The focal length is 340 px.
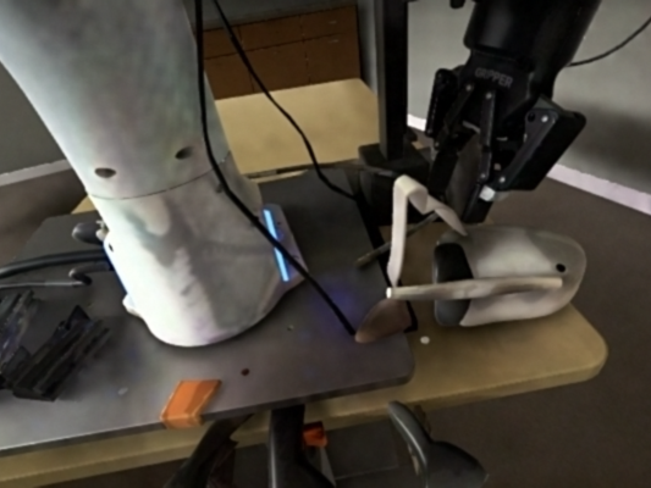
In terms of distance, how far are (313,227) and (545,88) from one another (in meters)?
0.278

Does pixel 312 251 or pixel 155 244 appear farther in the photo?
pixel 312 251

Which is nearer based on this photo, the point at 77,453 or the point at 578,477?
the point at 77,453

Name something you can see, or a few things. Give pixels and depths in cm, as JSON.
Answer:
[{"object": "cord", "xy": [343, 166], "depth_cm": 43.7}]

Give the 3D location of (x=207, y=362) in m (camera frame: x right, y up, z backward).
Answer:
(-0.100, -0.101, -0.295)

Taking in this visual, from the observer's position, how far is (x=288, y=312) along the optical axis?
0.327 metres

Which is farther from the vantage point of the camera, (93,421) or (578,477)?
(578,477)

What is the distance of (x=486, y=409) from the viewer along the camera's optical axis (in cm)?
97.3

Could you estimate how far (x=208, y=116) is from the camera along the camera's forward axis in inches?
9.61

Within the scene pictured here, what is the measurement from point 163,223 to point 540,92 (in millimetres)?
272

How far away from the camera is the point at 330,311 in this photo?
0.321m

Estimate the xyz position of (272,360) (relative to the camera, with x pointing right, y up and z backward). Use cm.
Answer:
(-4.3, -9.7, -28.7)

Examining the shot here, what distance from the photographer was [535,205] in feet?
5.666

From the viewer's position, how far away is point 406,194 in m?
0.263

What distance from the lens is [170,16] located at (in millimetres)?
199

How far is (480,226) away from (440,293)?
0.123 metres

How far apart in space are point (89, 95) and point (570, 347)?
1.308 ft

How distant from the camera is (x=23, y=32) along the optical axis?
0.168 m
